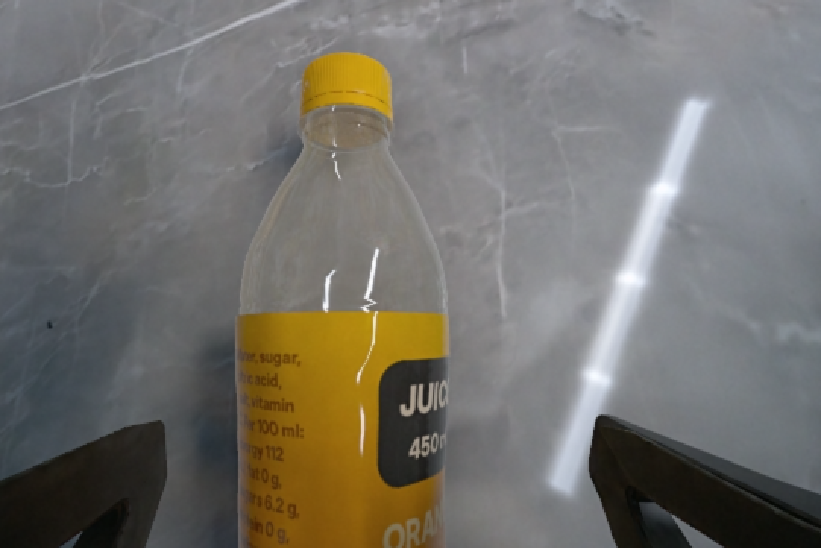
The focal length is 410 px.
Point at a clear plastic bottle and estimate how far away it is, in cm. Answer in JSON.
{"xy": [342, 220], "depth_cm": 10.0}
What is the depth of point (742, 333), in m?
0.144
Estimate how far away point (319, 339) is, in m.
0.091
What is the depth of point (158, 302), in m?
0.158
